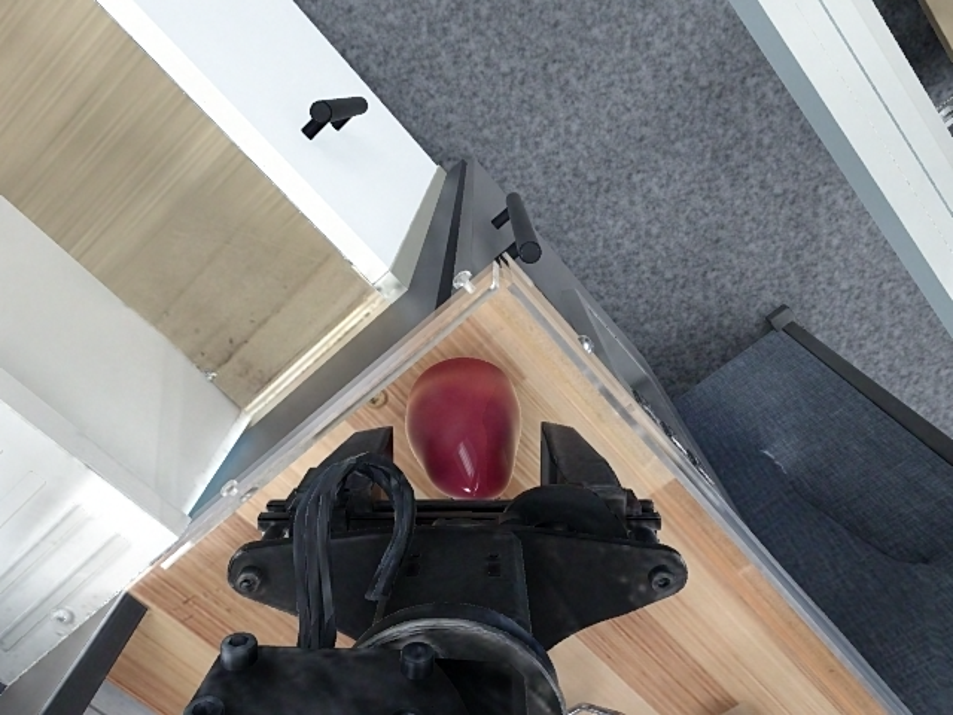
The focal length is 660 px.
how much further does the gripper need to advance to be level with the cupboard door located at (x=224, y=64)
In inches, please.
It's 6.6 inches.
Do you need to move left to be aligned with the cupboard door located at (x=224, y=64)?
Yes
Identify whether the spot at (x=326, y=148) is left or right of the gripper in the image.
Left.
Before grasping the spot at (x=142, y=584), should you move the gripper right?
No
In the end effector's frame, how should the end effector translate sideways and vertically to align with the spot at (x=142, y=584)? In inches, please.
The gripper should go 5.2 inches left and 2.9 inches down.
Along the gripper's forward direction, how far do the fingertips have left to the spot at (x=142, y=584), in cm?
3.9 centimeters more.
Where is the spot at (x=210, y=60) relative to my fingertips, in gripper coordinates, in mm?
In the end effector's own frame, reaching the spot at (x=210, y=60) takes a move of 128 millimeters left, 142 millimeters up and 155 millimeters forward.
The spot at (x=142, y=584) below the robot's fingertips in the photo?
Yes.
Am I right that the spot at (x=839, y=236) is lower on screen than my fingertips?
No.
